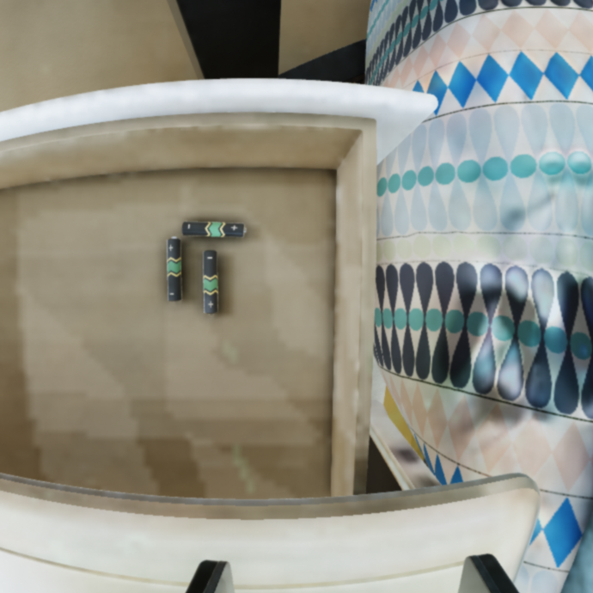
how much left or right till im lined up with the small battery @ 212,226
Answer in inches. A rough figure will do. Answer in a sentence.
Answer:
In the left-right direction, the small battery @ 212,226 is displaced from the claw by 3 in left.
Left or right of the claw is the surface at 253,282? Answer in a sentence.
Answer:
Compared with the jaws, the surface at 253,282 is off to the left.
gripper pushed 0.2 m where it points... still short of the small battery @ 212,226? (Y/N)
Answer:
N.
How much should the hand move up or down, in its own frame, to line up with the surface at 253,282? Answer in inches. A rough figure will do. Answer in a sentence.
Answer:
The TCP, moving up or down in gripper coordinates to center on the surface at 253,282, needs to go 3 in up.
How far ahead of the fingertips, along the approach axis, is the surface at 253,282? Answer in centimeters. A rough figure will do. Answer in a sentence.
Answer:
The remaining forward travel before the fingers are even with the surface at 253,282 is 19 cm.
